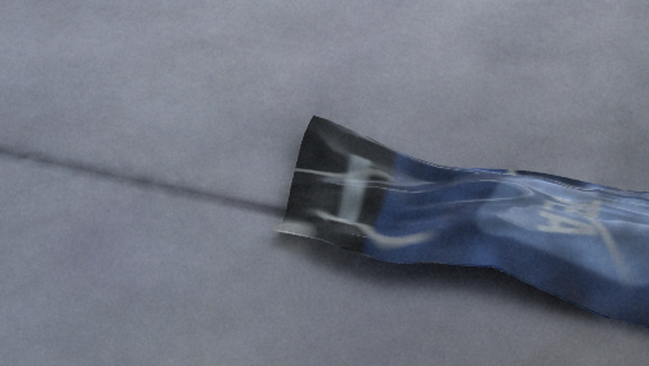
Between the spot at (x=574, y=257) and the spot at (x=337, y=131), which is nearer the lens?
The spot at (x=574, y=257).
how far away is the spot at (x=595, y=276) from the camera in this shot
214 millimetres.
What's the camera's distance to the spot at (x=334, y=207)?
233 millimetres.
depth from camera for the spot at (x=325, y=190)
235 millimetres.
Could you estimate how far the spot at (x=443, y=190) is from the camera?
237 millimetres.
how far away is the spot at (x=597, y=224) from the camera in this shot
221 millimetres.
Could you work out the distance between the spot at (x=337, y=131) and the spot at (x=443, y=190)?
26 millimetres.
